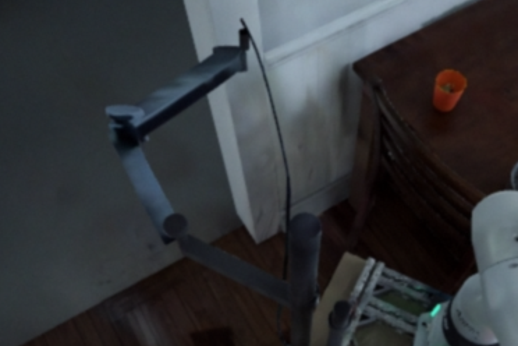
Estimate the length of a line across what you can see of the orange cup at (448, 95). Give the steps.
Physical span ≈ 10.0 cm
Opposite edges: (446, 111), (452, 71)
Apparent span = √((452 − 446)² + (111 − 71)²) = 40 px
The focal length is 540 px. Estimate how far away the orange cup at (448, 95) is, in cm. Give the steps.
Depth = focal length × physical span ÷ apparent span = 540 × 10.0 ÷ 40 = 135.0 cm
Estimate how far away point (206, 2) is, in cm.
108.8
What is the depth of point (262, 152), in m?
1.611
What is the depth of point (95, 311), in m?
1.993
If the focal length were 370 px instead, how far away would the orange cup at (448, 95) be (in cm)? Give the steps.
Depth = focal length × physical span ÷ apparent span = 370 × 10.0 ÷ 40 = 92.5 cm
